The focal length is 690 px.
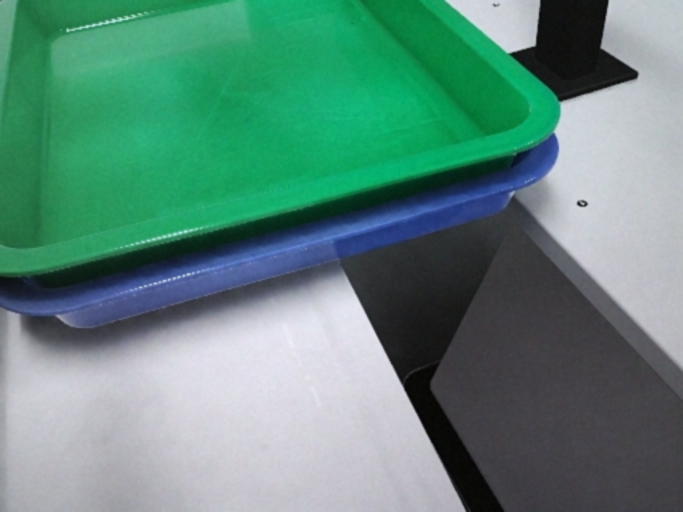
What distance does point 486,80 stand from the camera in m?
0.330

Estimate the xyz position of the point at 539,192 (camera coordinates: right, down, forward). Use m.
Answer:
(0.097, -0.031, 0.339)

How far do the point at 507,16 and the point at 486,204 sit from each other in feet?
0.750

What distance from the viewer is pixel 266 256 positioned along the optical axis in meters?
0.270

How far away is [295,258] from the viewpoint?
0.297 meters

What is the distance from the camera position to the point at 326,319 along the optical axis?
28.6 cm

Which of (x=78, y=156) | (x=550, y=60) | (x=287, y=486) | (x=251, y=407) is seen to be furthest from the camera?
(x=550, y=60)

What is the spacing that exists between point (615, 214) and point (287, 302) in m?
0.159

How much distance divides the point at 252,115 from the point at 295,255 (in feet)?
0.360

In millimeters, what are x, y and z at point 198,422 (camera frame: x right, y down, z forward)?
(-53, 61, 256)

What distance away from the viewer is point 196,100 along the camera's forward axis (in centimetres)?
38.8

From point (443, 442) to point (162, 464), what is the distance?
74.8 centimetres

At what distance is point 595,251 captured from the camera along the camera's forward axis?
306 millimetres

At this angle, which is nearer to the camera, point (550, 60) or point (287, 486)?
point (287, 486)

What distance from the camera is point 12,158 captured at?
0.316 meters

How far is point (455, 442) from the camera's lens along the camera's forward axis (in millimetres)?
939

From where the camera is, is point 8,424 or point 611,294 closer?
point 8,424
